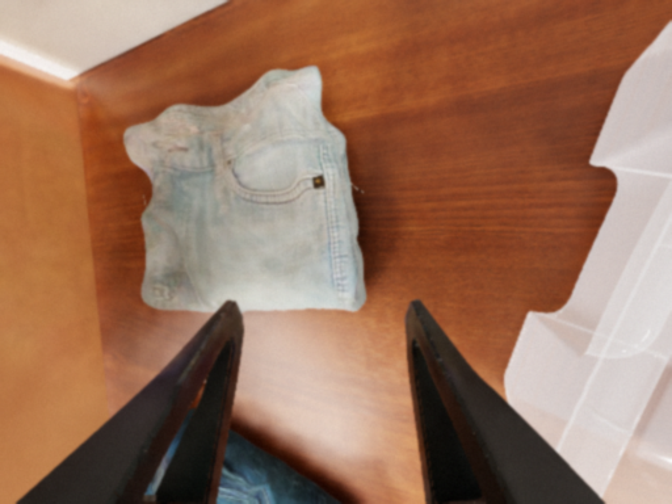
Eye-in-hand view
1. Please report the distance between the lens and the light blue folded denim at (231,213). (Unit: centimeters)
24.6cm
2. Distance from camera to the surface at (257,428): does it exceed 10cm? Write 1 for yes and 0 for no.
1
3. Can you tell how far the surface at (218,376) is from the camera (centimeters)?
9.8cm
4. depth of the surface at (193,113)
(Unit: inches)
10.1in
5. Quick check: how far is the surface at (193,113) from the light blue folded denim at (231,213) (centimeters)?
10.7cm
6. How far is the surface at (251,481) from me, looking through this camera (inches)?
10.1in
